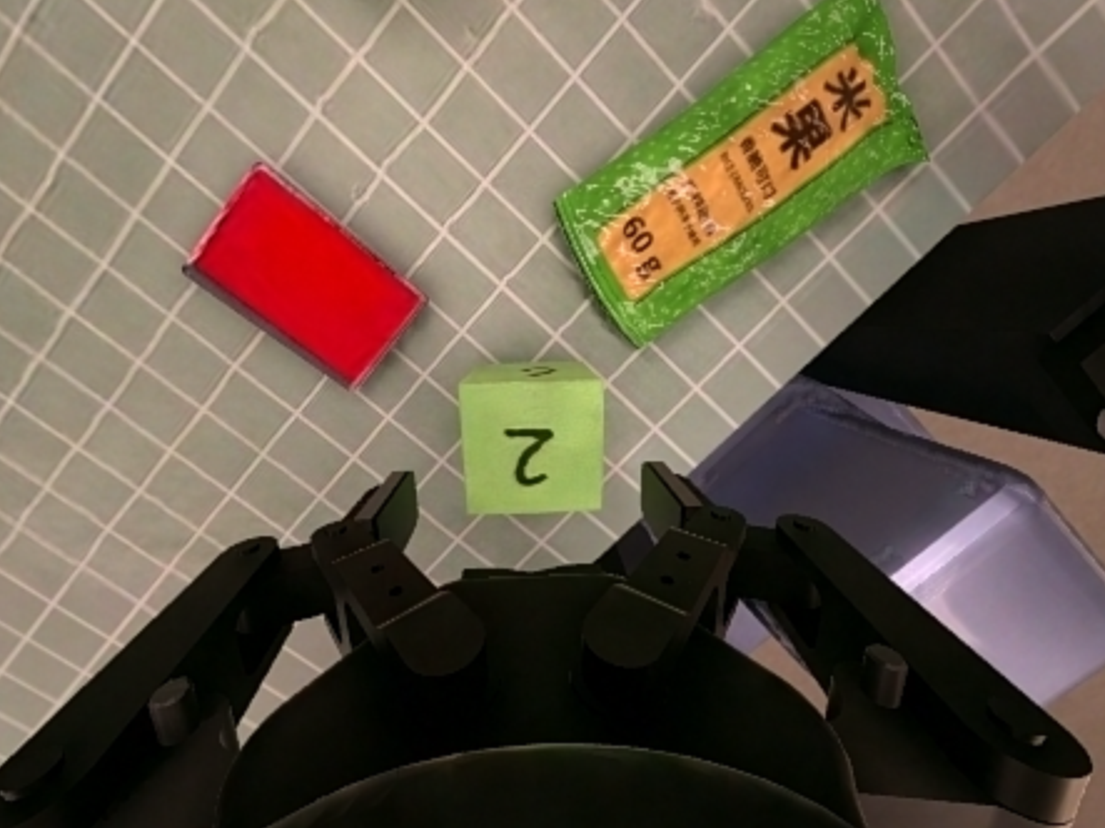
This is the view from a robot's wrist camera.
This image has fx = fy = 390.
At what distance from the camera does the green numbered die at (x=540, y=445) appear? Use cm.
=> 19.6 cm
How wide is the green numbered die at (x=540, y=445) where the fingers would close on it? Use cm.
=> 7.1 cm
